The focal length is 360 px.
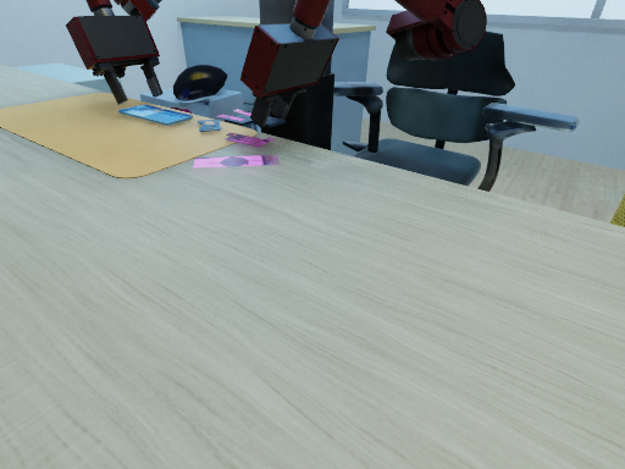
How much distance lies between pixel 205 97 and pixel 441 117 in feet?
3.658

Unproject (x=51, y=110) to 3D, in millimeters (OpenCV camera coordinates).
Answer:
(-587, -279, 822)

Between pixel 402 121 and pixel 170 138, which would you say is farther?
pixel 402 121

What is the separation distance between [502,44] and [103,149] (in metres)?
1.188

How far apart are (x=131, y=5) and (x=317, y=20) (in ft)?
2.367

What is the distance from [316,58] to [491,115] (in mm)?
809

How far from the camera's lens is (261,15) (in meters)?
0.928

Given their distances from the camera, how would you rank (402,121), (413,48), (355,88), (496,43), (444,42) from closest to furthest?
(444,42) → (413,48) → (496,43) → (355,88) → (402,121)

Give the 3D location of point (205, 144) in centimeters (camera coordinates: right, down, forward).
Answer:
(-19.3, -16.2, 65.8)

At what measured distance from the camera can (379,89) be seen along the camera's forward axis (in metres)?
1.399

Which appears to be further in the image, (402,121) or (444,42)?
(402,121)

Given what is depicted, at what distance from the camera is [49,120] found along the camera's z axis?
29.86 inches

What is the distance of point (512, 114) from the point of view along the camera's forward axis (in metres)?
1.110

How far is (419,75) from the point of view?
141.2 centimetres

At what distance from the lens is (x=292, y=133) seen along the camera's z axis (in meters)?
1.025

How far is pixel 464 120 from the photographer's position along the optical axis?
1.408 meters

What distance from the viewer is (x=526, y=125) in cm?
113.1
